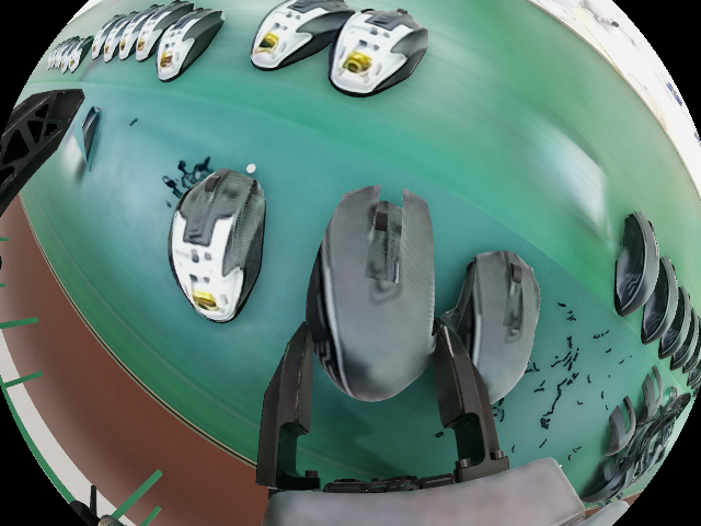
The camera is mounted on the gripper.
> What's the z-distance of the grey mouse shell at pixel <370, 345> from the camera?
That's 10 centimeters.
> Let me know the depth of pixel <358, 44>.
Roughly 15 centimeters.
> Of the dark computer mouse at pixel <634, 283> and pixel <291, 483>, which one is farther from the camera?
The dark computer mouse at pixel <634, 283>.
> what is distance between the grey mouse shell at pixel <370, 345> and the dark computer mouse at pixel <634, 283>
28 centimeters
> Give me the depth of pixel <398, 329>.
Close to 10 centimeters.
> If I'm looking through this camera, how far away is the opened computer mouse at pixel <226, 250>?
It's about 15 centimeters away.
